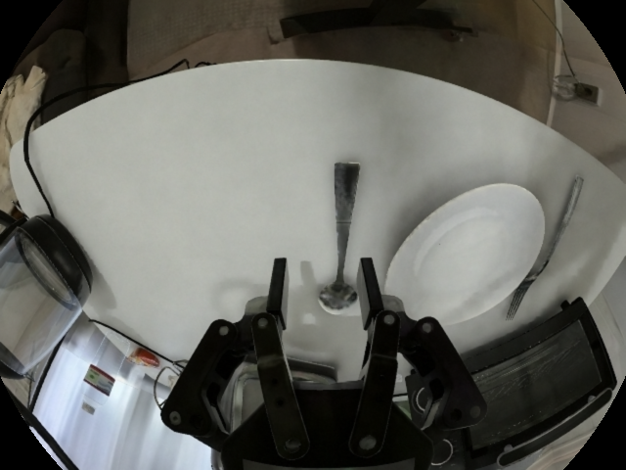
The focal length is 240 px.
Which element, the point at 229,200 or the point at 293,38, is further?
the point at 293,38

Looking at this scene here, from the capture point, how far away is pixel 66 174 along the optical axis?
14.7 centimetres

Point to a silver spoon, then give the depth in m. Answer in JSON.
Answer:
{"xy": [347, 179], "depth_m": 0.149}

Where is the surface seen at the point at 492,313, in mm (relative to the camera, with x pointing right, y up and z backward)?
(246, -108, -246)

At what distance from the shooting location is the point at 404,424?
0.216ft

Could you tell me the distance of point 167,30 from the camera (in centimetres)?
55.0

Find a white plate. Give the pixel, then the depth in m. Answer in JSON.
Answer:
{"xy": [443, 285], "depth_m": 0.206}

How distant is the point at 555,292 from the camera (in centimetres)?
22.7

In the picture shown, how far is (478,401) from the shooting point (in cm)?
6.4

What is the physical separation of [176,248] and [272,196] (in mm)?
112

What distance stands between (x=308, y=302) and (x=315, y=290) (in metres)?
0.02

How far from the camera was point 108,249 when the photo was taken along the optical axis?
20.4cm

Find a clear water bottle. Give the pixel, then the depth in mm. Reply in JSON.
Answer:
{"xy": [98, 391], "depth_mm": 242}

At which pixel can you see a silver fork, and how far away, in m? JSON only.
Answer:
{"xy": [574, 192], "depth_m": 0.129}

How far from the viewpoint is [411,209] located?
16.3cm

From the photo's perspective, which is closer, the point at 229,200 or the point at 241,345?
the point at 241,345

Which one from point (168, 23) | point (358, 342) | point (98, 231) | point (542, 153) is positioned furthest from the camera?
point (168, 23)

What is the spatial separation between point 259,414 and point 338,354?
256 mm

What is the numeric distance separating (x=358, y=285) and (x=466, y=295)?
161 mm

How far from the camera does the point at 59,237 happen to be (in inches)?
6.72

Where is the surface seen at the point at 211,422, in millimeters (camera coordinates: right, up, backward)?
(-39, -73, -65)
